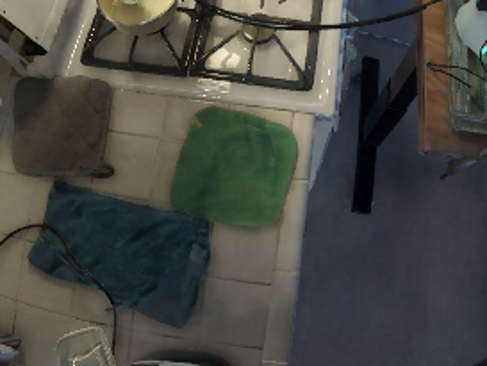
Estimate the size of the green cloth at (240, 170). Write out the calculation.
Actual size ≈ 19.6 cm
Edges: (180, 153), (290, 185)
Size in pixels = √((290 - 180)² + (185 - 153)²) = 115 px
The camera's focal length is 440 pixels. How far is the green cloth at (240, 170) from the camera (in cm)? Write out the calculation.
Distance = focal length · actual size / size in pixels = 440 · 19.6 / 115 = 75.0 cm
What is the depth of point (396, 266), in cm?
159.3
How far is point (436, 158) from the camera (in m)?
1.762
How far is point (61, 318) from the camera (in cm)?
60.9
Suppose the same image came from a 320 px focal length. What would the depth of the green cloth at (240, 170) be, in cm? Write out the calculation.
Distance = focal length · actual size / size in pixels = 320 · 19.6 / 115 = 54.5 cm
